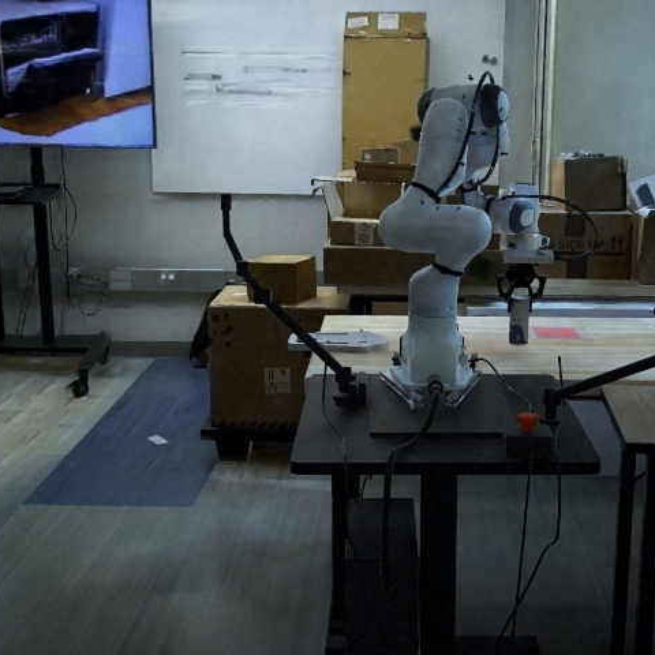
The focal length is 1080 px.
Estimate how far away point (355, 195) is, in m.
4.350
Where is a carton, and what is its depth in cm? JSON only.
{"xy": [569, 178], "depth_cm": 415.0}
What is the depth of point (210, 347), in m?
4.176
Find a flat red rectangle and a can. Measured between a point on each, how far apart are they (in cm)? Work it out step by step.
Flat red rectangle: at (572, 335), depth ≈ 323.4 cm
Can: at (516, 315), depth ≈ 295.5 cm
Gap across the image ≈ 20.5 cm
Depth gap = 323.4 − 295.5 = 27.9 cm
Total distance = √(gap across the image² + depth gap²) = √(20.5² + 27.9²) = 34.6 cm
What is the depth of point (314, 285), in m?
4.337
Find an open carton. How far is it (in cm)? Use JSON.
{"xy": [360, 213], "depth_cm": 436.0}
